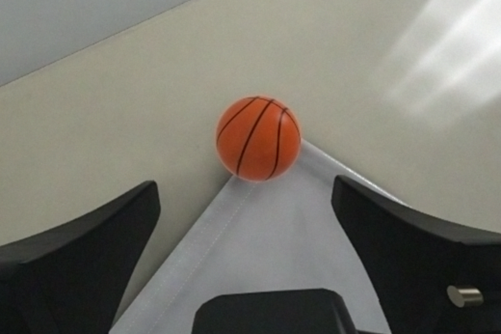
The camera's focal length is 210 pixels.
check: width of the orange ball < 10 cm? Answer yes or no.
yes
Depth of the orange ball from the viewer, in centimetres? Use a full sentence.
From where the picture was taken, the orange ball is about 12.4 cm away.
